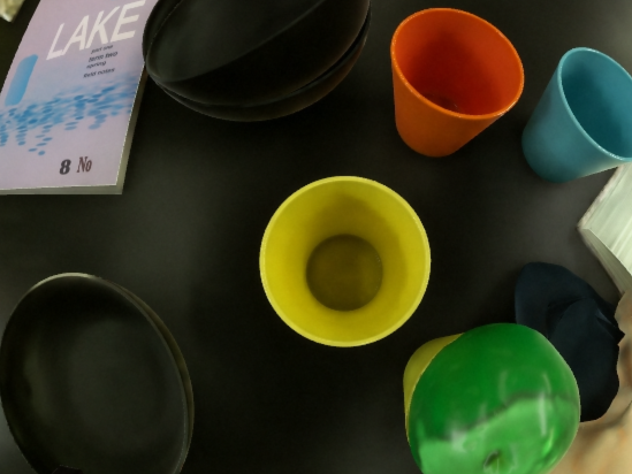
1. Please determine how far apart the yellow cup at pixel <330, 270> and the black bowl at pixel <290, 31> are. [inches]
5.9 in
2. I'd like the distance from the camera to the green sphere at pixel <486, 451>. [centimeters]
10.7 cm
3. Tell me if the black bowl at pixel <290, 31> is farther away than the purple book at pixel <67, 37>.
no
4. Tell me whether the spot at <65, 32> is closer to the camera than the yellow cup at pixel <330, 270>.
no
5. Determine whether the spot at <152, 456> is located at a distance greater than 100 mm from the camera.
yes
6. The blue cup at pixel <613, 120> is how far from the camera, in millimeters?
200 mm
